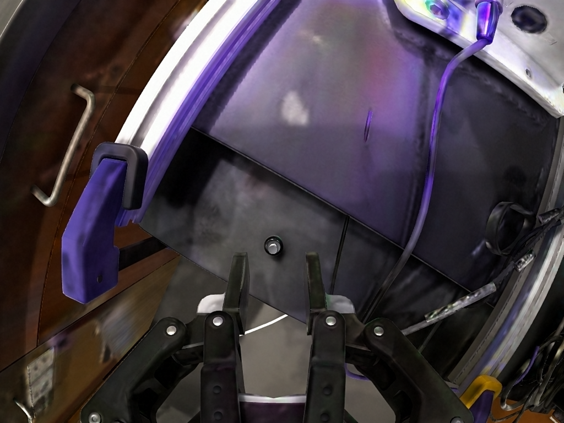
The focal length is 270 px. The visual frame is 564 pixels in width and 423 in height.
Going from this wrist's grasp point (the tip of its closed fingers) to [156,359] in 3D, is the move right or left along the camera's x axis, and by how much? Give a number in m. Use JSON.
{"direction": "left", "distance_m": 0.043}

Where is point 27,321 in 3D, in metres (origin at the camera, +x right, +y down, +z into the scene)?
(-0.309, 0.134, 0.210)

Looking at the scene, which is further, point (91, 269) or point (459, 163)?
point (459, 163)

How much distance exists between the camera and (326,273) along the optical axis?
17.3 cm

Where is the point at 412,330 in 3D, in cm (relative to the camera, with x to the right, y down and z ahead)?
(8.1, 7.4, 14.7)

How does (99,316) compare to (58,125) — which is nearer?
(58,125)

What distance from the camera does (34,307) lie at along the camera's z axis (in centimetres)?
22.2

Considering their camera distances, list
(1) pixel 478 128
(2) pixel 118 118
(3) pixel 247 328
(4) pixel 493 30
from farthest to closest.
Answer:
(3) pixel 247 328 > (2) pixel 118 118 > (1) pixel 478 128 > (4) pixel 493 30

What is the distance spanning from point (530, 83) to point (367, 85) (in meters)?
0.119

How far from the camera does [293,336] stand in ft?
3.362

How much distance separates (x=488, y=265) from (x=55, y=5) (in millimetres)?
327

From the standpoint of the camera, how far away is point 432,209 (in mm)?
148

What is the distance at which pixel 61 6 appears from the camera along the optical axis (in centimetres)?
9.3

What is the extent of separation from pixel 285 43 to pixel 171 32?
0.618 feet

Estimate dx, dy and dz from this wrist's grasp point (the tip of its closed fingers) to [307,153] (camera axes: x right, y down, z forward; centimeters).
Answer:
(1.7, -5.9, 0.4)

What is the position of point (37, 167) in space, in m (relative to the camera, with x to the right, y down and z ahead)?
(-0.210, -0.038, 0.167)

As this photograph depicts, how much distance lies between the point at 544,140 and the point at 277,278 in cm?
23.9

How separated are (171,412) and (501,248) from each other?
1.528 metres

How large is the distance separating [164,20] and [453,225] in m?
0.316

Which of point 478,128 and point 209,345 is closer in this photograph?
point 209,345

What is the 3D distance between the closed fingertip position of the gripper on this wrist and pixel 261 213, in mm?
40

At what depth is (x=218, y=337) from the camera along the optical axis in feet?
0.299

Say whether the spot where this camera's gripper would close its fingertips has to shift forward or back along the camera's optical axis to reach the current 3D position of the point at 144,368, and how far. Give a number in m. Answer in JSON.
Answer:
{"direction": "back", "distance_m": 0.064}

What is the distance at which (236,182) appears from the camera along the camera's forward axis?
169mm

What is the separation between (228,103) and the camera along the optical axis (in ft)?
0.475

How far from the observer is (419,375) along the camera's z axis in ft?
0.244

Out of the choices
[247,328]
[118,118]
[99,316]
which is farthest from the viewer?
[247,328]
